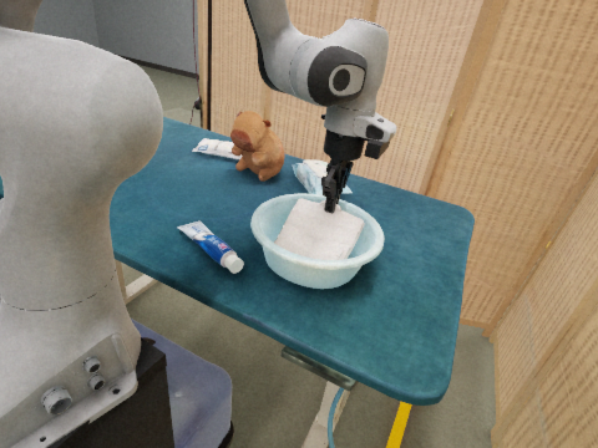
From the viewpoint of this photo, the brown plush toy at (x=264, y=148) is 38.9 inches away.
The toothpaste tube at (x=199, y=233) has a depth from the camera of 29.2 inches.
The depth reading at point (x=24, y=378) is 14.1 inches.
